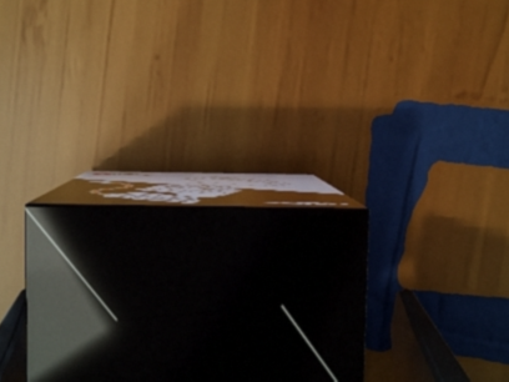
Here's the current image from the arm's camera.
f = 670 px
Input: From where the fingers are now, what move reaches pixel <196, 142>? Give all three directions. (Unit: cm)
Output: Left: 0.5 cm, up: 1.6 cm and forward: 4.4 cm
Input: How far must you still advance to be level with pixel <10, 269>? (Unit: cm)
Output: 3.0 cm
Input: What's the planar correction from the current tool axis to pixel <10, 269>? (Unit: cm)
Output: Left: 5.4 cm and down: 1.4 cm
